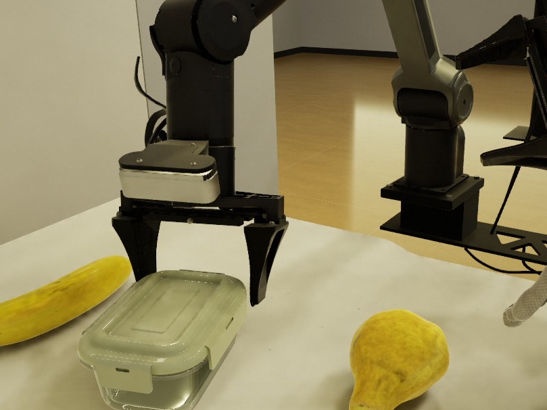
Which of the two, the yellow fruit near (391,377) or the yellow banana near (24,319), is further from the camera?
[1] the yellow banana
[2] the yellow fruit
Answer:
1
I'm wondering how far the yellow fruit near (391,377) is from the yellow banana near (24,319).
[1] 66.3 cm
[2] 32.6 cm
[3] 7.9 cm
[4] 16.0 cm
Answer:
2
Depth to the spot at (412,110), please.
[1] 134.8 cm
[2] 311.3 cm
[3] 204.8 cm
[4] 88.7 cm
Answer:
4
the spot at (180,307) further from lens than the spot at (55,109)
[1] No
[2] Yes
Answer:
1
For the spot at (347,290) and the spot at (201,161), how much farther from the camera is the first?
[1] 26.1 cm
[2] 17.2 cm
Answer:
2
